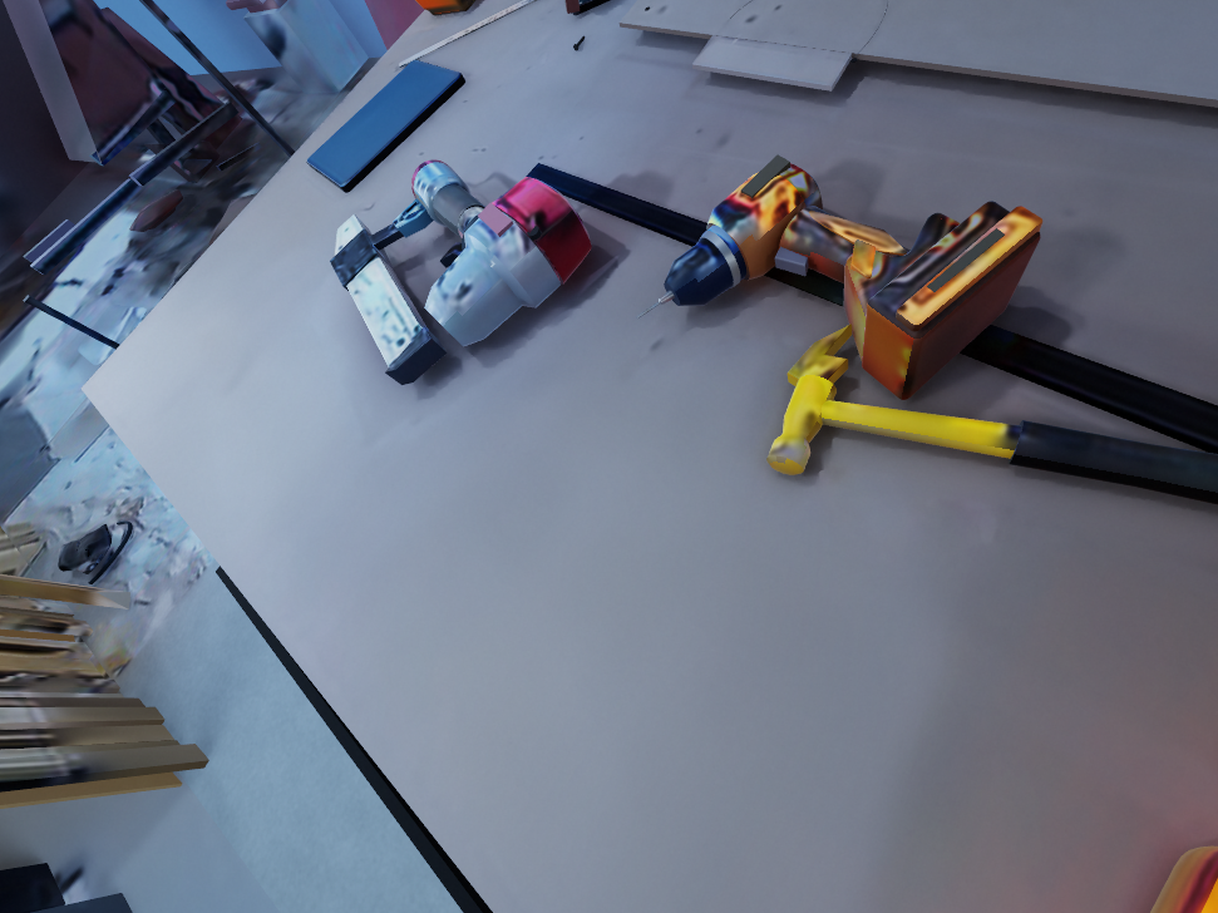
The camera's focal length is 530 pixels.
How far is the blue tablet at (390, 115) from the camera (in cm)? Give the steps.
True span ≈ 26.0 cm
Opposite edges: (325, 177), (443, 67)
Apparent span = √((443 - 325)² + (177 - 67)²) = 161 px
Distance = focal length · true span / apparent span = 530 · 26.0 / 161 = 85.6 cm
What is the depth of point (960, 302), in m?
0.324
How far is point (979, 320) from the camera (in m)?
0.360
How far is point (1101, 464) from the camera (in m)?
0.311
